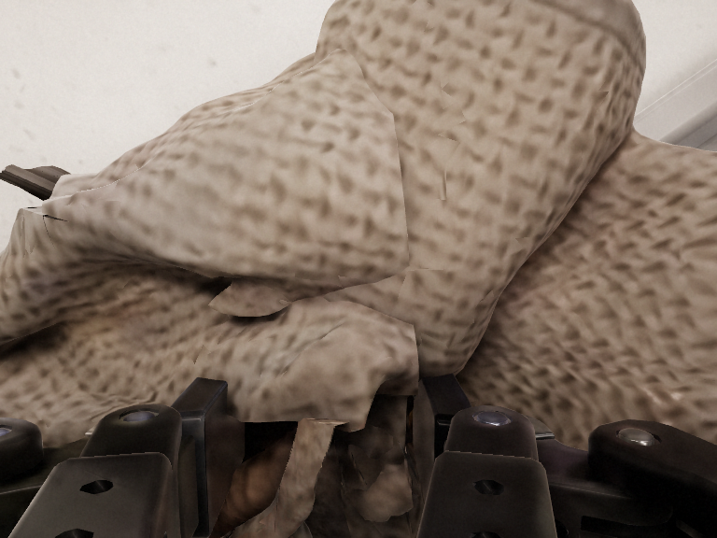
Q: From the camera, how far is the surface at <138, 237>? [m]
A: 0.105
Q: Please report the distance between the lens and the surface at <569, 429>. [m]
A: 0.123
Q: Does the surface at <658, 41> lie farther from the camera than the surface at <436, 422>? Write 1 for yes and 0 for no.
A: 1
